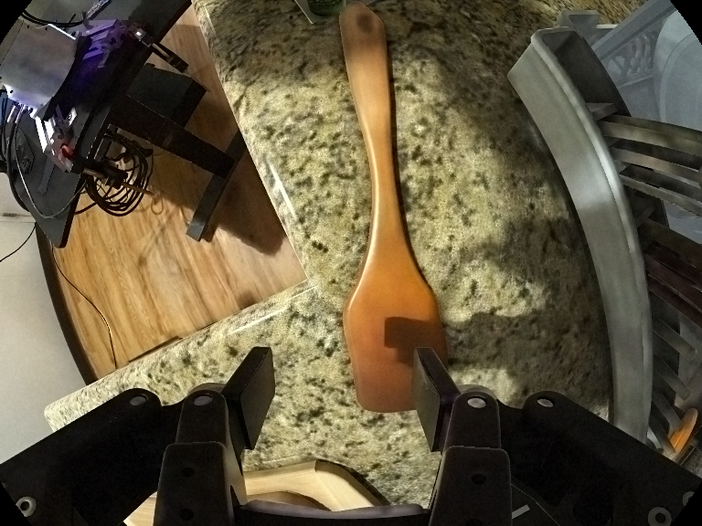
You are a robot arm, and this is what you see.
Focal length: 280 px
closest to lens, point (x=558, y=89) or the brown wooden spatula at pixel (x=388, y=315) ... Point (x=558, y=89)
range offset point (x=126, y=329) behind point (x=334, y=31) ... 922 millimeters
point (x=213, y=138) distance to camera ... 1029 millimeters
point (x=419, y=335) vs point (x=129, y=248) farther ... Point (x=129, y=248)
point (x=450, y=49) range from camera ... 181 millimeters
